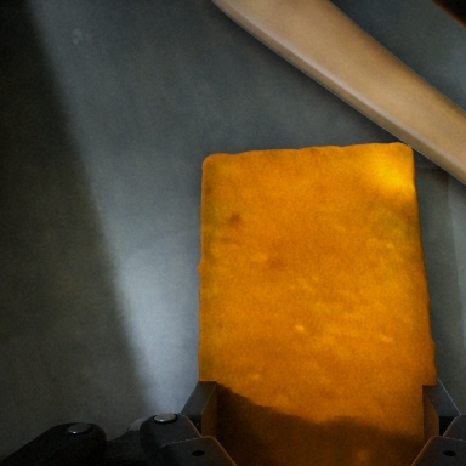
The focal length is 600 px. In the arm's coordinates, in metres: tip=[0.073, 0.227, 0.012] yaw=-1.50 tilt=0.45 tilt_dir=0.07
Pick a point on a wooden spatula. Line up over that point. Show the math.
Wooden spatula: at (380, 80)
Where the gripper would land: (319, 404)
Gap right in the picture ~ 0.024 m
Gap up in the picture ~ 0.121 m
Picture right, in the arm's axes = (cos(yaw), sin(yaw)) = (cos(-1.50), sin(-1.50)) = (0.071, -0.997)
Picture up, in the arm's axes = (-sin(yaw), cos(yaw)) = (0.997, 0.071)
Move = gap right * picture right + gap up * picture up = 0.024 * (0.071, -0.997) + 0.121 * (0.997, 0.071) = (0.122, -0.015) m
Goal = tip + move = (0.073, 0.227) + (0.122, -0.015) = (0.195, 0.212) m
Distance to move = sqrt(0.122**2 + (-0.015)**2) = 0.123 m
Lined up before the move (within 0.02 m)? 0.123 >= 0.02, so no
